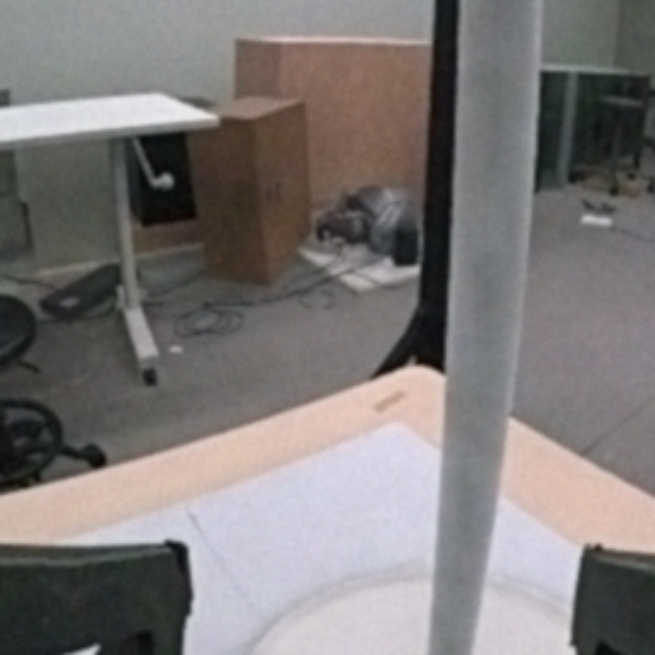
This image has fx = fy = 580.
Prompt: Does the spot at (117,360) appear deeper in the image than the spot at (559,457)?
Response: yep

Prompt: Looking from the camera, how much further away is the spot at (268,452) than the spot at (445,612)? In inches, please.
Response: 12.2

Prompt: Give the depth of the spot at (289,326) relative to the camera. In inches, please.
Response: 79.6

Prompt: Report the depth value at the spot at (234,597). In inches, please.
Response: 13.5

